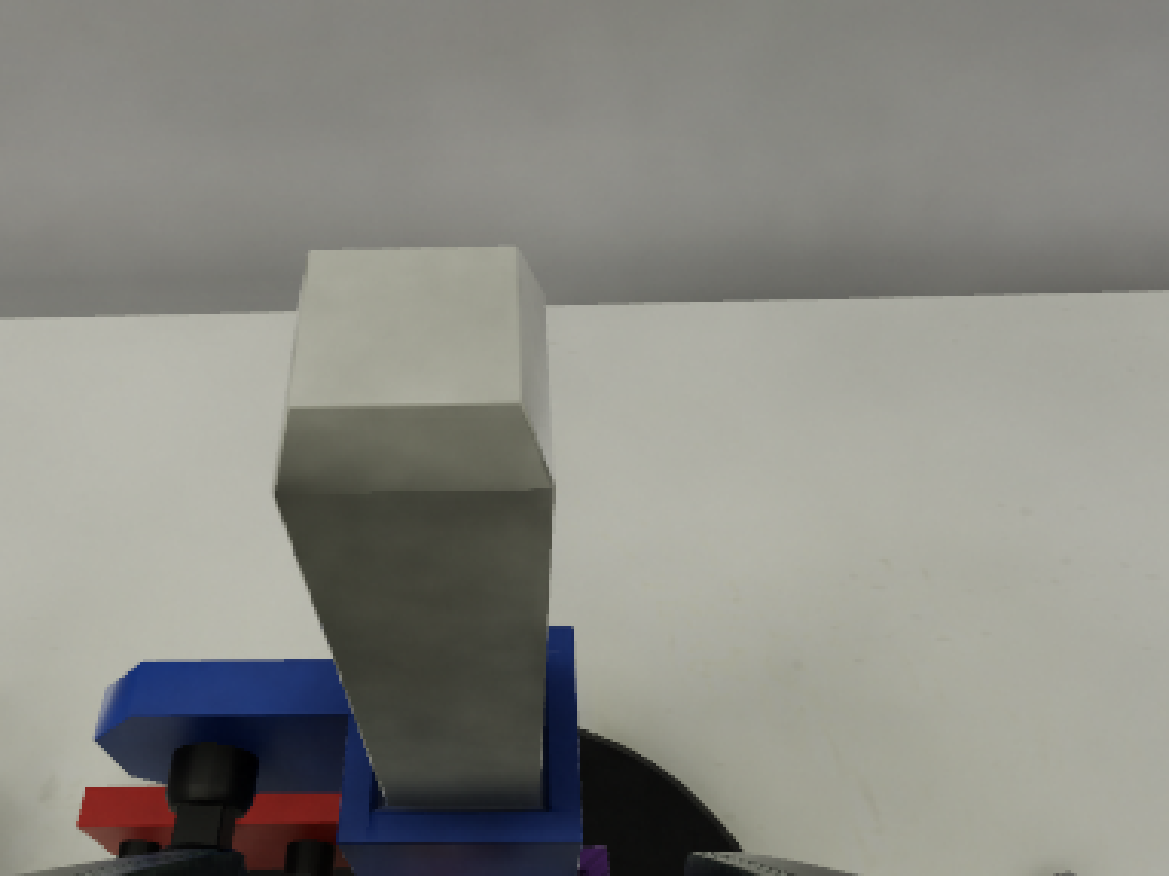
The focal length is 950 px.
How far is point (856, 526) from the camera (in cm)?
43.2
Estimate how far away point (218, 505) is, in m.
0.439
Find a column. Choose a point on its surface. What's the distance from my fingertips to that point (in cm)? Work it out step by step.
Where the fingertips would meet: at (478, 845), depth ≈ 10.1 cm
Column: at (434, 480), depth ≈ 5.9 cm
Ahead = object depth − fingertip depth = 5.9 − 10.1 = -4.2 cm
Right of the fingertips ≈ -0.1 cm
Down from the fingertips ≈ -3.6 cm
Straight-line distance = √(ahead² + right² + down²) = √((-4.2)² + (-0.1)² + (-3.6)²) = 5.5 cm
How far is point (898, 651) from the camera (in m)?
0.398
